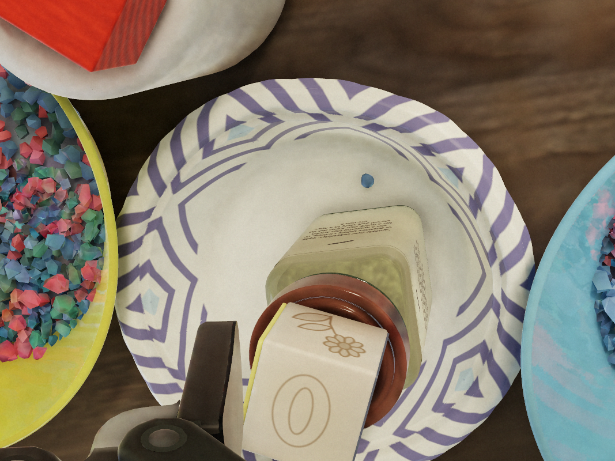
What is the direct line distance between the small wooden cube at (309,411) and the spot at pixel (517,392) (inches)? 6.3 inches
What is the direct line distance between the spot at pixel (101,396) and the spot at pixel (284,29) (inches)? 6.9 inches
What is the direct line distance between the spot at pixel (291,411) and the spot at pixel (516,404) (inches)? 6.4 inches
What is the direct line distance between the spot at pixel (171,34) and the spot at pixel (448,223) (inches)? 5.5 inches
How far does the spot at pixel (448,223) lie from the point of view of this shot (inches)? 13.0 inches
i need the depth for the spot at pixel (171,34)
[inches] 9.1 inches
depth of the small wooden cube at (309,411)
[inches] 8.3 inches
